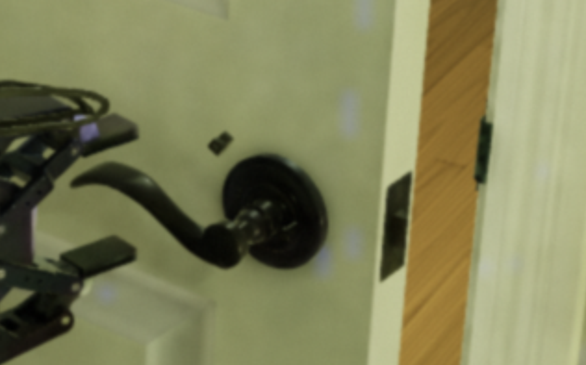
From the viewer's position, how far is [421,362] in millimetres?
2792

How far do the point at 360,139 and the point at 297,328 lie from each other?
0.424ft

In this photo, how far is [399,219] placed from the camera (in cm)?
115.6

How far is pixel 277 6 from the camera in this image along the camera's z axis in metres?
1.135

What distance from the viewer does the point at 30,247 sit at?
113.1 centimetres

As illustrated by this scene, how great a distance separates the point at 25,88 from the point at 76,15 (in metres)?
0.199

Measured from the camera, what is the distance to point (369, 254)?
3.805ft

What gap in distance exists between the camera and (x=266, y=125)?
116.8 cm

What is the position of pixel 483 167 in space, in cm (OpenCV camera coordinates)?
(10.7, -0.8, 124.1)

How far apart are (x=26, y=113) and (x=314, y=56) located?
0.498 feet

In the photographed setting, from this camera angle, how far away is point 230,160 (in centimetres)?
119.1

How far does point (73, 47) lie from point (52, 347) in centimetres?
20.3

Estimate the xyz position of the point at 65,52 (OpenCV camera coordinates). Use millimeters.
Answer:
(-128, -73, 1233)

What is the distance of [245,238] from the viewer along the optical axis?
3.751ft

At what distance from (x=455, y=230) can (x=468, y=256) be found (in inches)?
2.95

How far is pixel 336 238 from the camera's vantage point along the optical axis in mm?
1169

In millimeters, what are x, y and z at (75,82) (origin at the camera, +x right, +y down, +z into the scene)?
(-123, -56, 1237)
